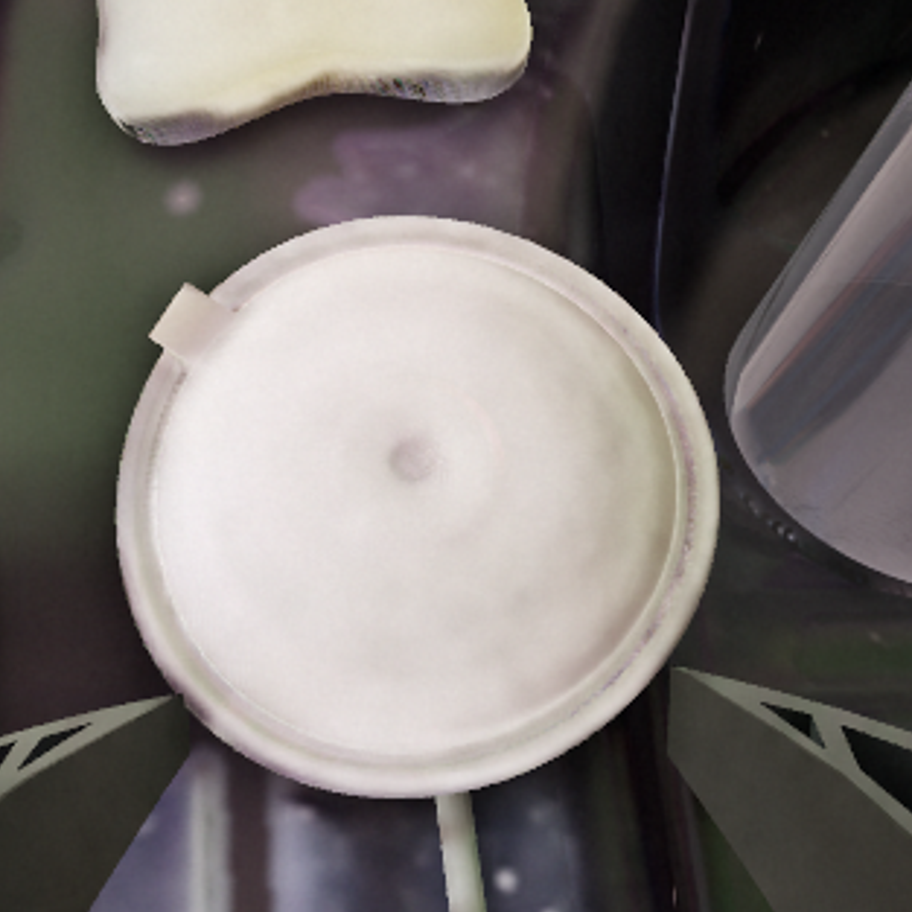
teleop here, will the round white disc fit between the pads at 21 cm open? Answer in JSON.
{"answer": true}
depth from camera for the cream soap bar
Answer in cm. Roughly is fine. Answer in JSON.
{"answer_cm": 14}
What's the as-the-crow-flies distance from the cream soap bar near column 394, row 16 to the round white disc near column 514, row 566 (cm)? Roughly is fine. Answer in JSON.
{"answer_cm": 11}
